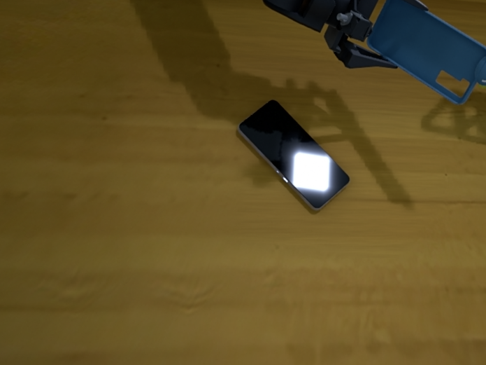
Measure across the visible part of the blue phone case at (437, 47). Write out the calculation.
True size ≈ 8.1 cm
Edge pixels: (418, 80), (451, 25)
Size in pixels = √((451 - 418)² + (80 - 25)²) = 64 px
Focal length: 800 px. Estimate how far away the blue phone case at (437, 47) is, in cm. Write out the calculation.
Distance from the camera = focal length × true size / size in pixels = 800 × 8.1 / 64 = 101.2 cm
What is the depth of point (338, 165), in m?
1.12
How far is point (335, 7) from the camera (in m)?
1.00
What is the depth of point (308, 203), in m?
1.10
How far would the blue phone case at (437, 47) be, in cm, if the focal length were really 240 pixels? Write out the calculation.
Distance from the camera = focal length × true size / size in pixels = 240 × 8.1 / 64 = 30.4 cm
